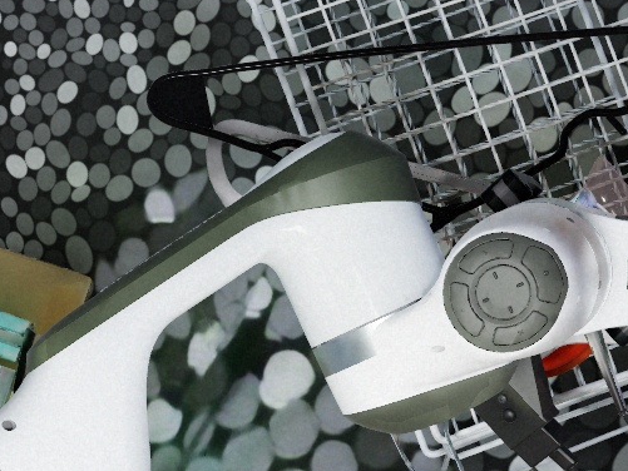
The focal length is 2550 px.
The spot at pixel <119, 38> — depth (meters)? 2.21
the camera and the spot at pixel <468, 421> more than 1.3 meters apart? yes
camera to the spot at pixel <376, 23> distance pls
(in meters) 2.20
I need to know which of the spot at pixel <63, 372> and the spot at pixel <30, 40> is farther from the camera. spot at pixel <30, 40>
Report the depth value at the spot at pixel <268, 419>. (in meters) 2.16
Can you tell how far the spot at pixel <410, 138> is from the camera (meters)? 1.85
